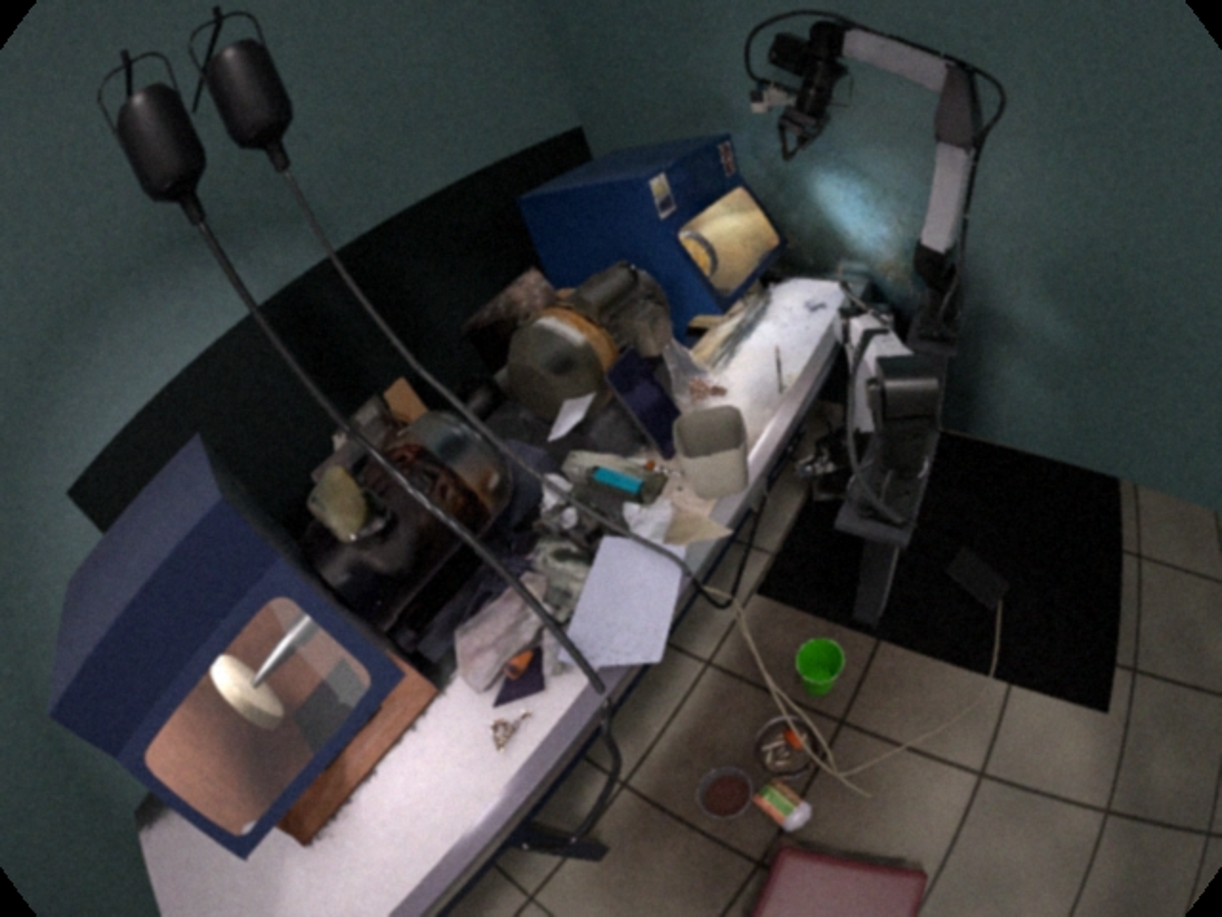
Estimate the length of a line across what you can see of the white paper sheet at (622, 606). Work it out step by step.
Physical size ≈ 11.2 cm
Opposite edges: (582, 593), (670, 622)
Apparent size = √((670 - 582)² + (622 - 593)²) = 93 px
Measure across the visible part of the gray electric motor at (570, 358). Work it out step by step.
Physical size ≈ 28.7 cm
Opposite edges: (519, 397), (662, 290)
Apparent size = √((662 - 519)² + (397 - 290)²) = 179 px
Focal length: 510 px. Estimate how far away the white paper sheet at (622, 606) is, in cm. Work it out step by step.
Distance from the camera = focal length · physical size / apparent size = 510 · 11.2 / 93 = 61.4 cm
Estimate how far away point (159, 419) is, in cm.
61.4
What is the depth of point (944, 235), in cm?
66.4
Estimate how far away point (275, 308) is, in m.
0.74
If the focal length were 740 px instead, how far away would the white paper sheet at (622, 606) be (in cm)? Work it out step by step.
Distance from the camera = focal length · physical size / apparent size = 740 · 11.2 / 93 = 89.1 cm
